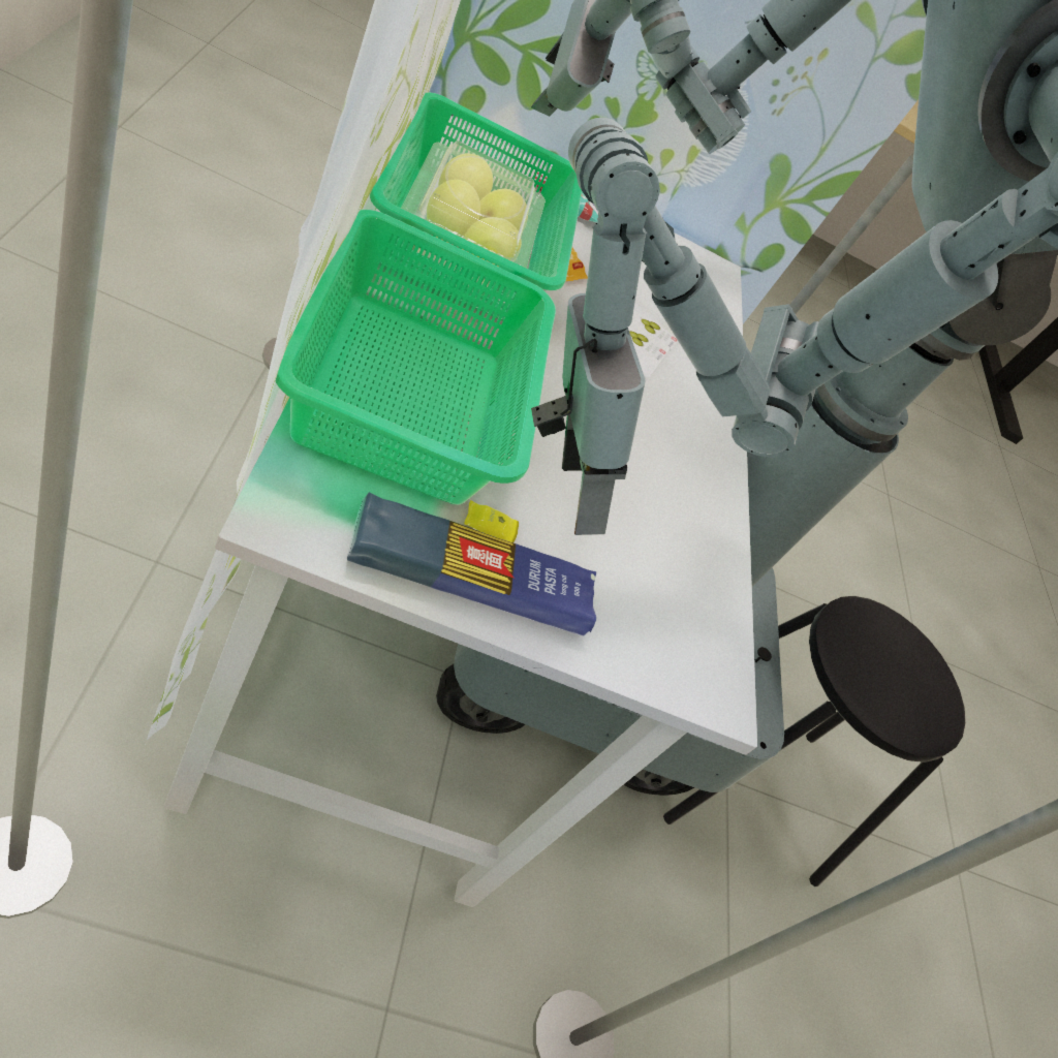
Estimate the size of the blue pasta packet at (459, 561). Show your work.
Physical span ~ 26.0 cm
Edge pixels: (354, 525), (593, 608)
Span in the image = sqrt((593 - 354)**2 + (608 - 525)**2) = 253 px
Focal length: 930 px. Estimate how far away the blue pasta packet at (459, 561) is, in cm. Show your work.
Depth = focal length * physical span / span in the image = 930 * 26.0 / 253 = 95.6 cm
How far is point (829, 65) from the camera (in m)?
1.441
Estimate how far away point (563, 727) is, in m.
1.526
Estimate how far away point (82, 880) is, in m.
1.317
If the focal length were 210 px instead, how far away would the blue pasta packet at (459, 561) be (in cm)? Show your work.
Depth = focal length * physical span / span in the image = 210 * 26.0 / 253 = 21.6 cm
